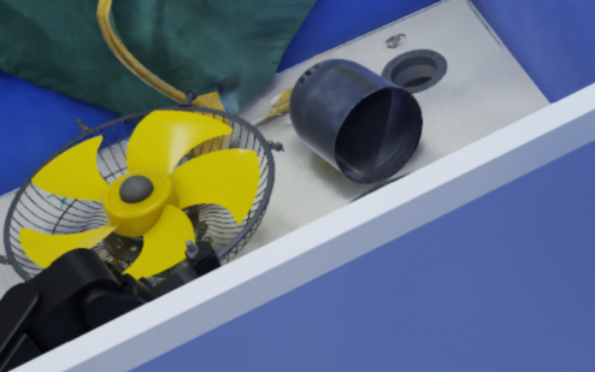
[request] Guess how far the dark motor housing cover at (x=351, y=112) is from the lens. (in m) Return JSON.
[reply] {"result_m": 3.34}
[request] What distance is the dark grey grommet at (x=431, y=65) from the camera at in m? Return JSON.
[reply] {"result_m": 3.42}
[request] please estimate depth for the yellow fan blade at (x=69, y=171)
(in m) Return JSON.
[reply] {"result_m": 3.22}
[request] I'm checking: the spot at (x=52, y=82) further than 8 m from the camera? Return JSON.
[reply] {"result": false}
[request] Depth to the spot at (x=345, y=228), please. (in m) Return JSON.
[reply] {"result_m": 2.46}
[request] From where this photo was taken, how far away is the dark cap nut at (x=134, y=186) in m? Return JSON.
[reply] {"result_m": 3.14}
[request] Camera distance of the spot at (x=472, y=297) in m? Return JSON.
[reply] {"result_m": 2.55}
